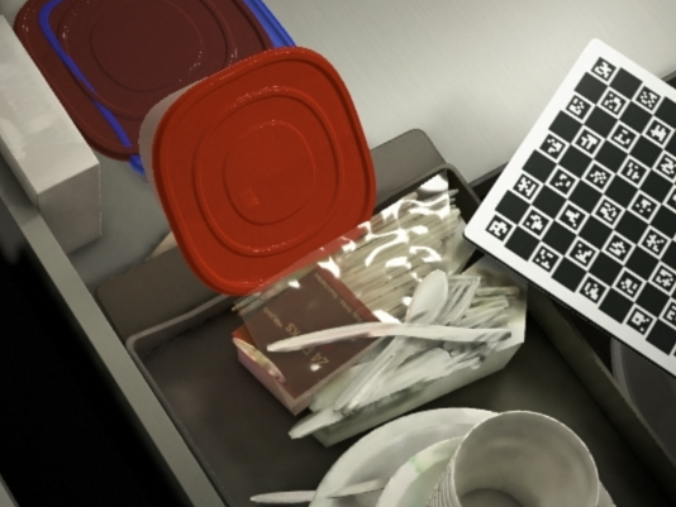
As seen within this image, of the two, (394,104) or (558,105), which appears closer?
(558,105)

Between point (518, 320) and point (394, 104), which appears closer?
point (518, 320)

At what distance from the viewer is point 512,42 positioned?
1.376m

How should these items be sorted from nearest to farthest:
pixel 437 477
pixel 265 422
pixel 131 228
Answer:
pixel 437 477 < pixel 265 422 < pixel 131 228

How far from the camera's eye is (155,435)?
42.79 inches

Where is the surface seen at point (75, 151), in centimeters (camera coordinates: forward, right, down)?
(114.6, -18.4, -7.2)

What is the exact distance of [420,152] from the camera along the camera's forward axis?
126.7cm

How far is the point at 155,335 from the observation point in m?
1.149

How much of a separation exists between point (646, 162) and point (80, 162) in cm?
41.4

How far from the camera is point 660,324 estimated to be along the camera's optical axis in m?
1.163

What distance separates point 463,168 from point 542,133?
12.8 cm

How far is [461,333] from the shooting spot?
1.135 metres

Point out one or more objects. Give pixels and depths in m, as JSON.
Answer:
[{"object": "white box", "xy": [10, 118], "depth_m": 1.151}, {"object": "white plastic utensil", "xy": [427, 371], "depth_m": 1.129}]

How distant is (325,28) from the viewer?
1.359 m

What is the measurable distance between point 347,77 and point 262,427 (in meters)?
0.331

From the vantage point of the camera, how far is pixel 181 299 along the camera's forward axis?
1.192 metres

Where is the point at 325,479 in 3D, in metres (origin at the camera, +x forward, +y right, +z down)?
(1.097, -0.008, 0.152)

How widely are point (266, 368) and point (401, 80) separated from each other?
339 millimetres
